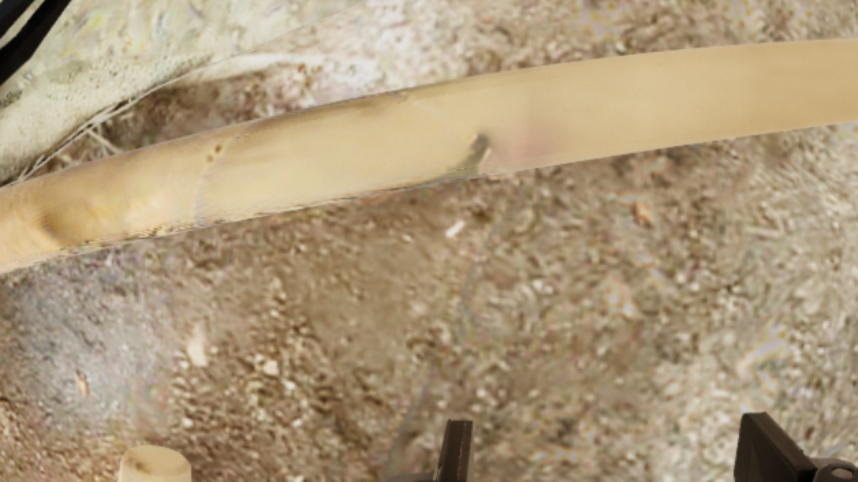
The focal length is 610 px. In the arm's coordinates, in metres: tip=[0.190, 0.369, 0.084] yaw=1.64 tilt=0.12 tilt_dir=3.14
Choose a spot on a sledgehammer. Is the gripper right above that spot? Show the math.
Sledgehammer: at (707, 83)
Spot straight below the gripper: (565, 360)
Gap right in the picture ≈ 0.048 m
Gap up in the picture ≈ 0.116 m
Picture right, in the arm's axes = (cos(yaw), sin(yaw)) = (cos(1.64), sin(1.64)) = (-0.069, 0.998)
Picture up, in the arm's axes = (-sin(yaw), cos(yaw)) = (-0.998, -0.069)
Move = gap right × picture right + gap up × picture up = 0.048 × (-0.069, 0.998) + 0.116 × (-0.998, -0.069) = (-0.119, 0.040) m
Goal = tip + move = (0.190, 0.369) + (-0.119, 0.040) = (0.071, 0.409) m
Distance to move = √((-0.119)² + 0.040²) = 0.126 m
Lined up (within 0.02 m)? 0.126 ≥ 0.02, so no
